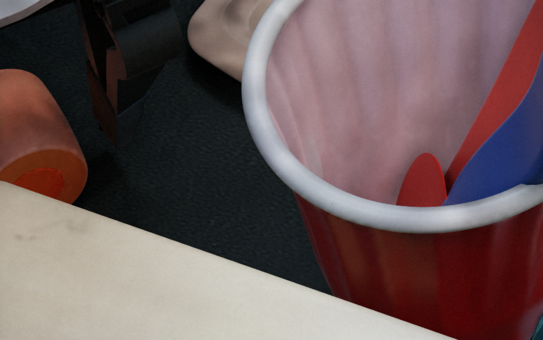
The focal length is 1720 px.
Q: From where this photo was taken, how far away is the spot at column 311, row 332 in cm? Digits only.
A: 40.9
Q: What's the depth to the spot at column 162, row 240 in cm? Digits only.
A: 43.1
Q: The spot at column 325, row 42 — depth in cm? Digits only.
A: 48.9
Q: Need to know how much deeper the spot at column 485, row 332 is than the spot at column 299, row 326. Measure in cm. Digits only.
A: 7.6
Q: What's the distance from my viewpoint to the spot at column 194, row 165 in cm? Digits only.
A: 58.8
Q: From where this photo was taken, how far away is the spot at column 284, row 269 in cm? Digits only.
A: 55.8
Q: Give the 3D distance separating the spot at column 485, row 332 and the spot at column 194, row 165. Measure in cm. Digits only.
A: 14.2
Q: Estimate how far the spot at column 325, row 42 lies from the spot at column 299, row 326 in the physical scene. Measure in cm. Digits only.
A: 10.8
